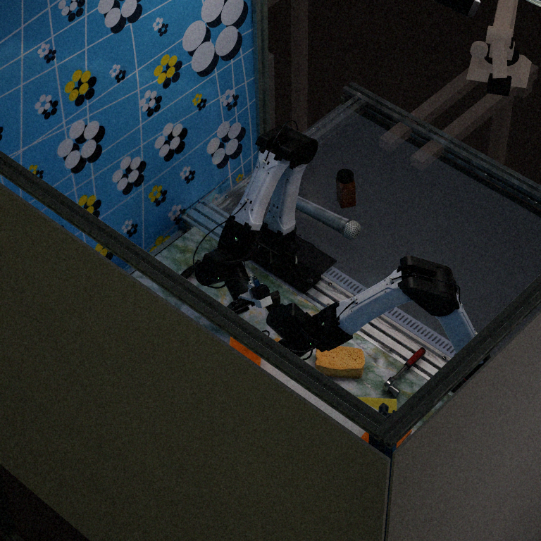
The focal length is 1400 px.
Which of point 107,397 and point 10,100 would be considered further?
point 10,100

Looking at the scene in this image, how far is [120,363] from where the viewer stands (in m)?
2.36

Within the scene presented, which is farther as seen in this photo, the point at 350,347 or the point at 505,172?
the point at 505,172

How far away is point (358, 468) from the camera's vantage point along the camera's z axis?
1.98m

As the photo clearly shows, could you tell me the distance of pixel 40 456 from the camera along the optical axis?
2933 millimetres

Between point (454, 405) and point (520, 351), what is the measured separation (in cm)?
17.3

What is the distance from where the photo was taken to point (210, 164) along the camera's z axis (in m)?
3.58

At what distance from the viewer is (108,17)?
2.99 meters

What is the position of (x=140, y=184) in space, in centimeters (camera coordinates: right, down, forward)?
(-31.6, -21.0, 339.8)

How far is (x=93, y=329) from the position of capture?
2.36 m

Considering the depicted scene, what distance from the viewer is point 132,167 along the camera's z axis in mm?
3340

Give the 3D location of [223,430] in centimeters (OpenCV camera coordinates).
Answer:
(-7.5, 25.4, 222.3)

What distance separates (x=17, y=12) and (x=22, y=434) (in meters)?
0.87

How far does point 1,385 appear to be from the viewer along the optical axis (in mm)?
2849

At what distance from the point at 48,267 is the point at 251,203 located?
0.90m

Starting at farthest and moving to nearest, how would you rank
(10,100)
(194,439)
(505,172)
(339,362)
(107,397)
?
(505,172), (339,362), (10,100), (107,397), (194,439)

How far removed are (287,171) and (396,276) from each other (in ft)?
1.53
